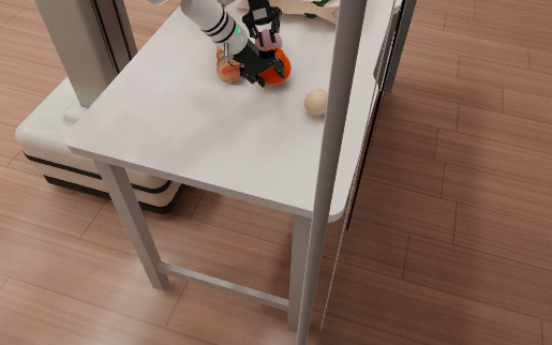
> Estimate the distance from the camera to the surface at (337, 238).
1.66 meters
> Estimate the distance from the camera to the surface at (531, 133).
2.01 meters
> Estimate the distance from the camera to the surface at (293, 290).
1.22 meters
